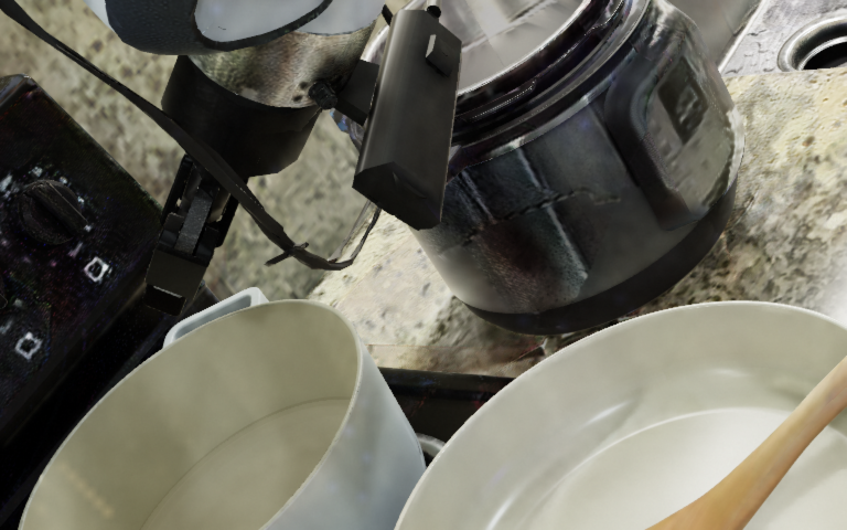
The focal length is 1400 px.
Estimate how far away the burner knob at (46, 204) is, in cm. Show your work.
True size ≈ 4.4 cm
Edges: (35, 182), (64, 241)
Apparent size = √((64 − 35)² + (241 − 182)²) = 66 px
Distance = focal length × true size / apparent size = 1400 × 4.4 / 66 = 93.3 cm
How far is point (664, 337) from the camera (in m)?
0.797
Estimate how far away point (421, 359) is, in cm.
109.5
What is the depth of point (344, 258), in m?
1.274
